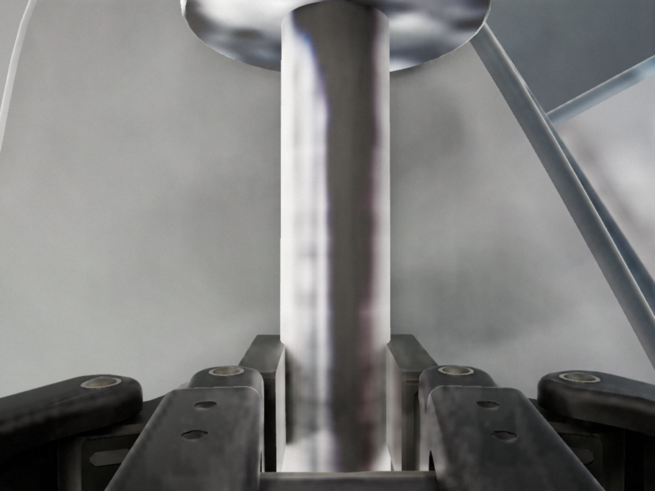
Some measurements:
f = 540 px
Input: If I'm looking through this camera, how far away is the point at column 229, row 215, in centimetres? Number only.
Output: 18.2
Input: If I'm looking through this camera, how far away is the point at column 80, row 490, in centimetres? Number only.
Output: 7.8
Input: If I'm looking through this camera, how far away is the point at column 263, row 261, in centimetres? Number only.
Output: 17.9
